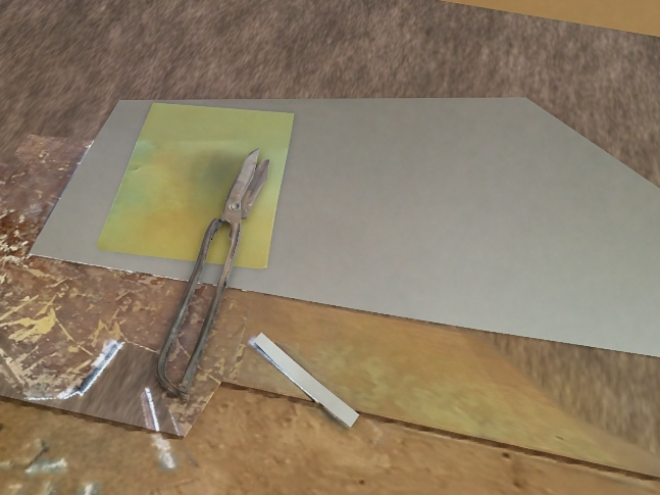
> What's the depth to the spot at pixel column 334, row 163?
4.6 ft
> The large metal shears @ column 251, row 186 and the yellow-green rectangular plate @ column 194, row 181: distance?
0.3 ft
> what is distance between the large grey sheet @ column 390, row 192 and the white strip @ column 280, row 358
1.3 ft
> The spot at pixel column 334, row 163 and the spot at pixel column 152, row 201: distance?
1.1 ft
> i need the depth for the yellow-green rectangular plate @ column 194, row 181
4.4 ft
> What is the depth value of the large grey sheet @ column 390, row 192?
4.5 ft
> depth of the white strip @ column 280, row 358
3.6 ft
